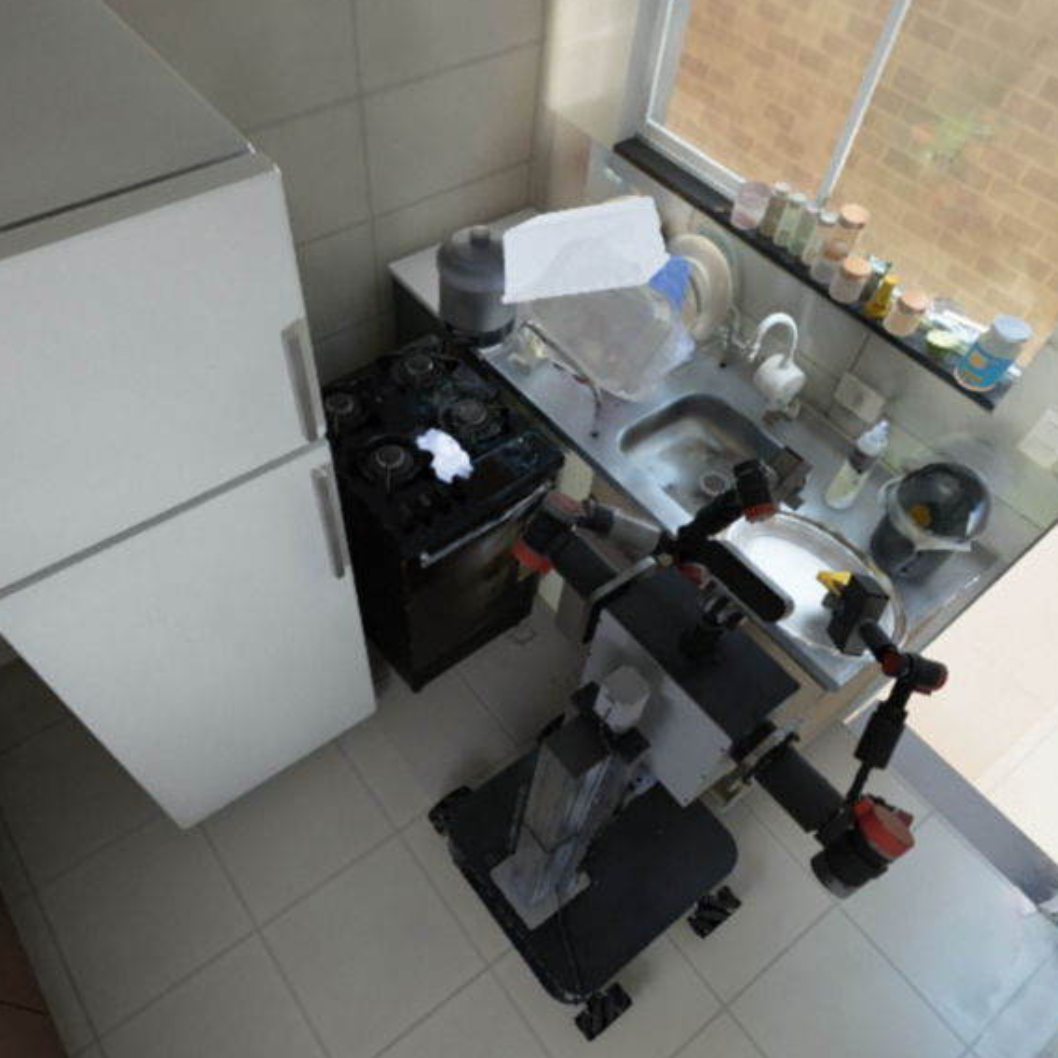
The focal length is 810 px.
depth at the white plastic box seen at column 593, row 254: 1.81m
the white plastic box seen at column 593, row 254 len: 0.40m
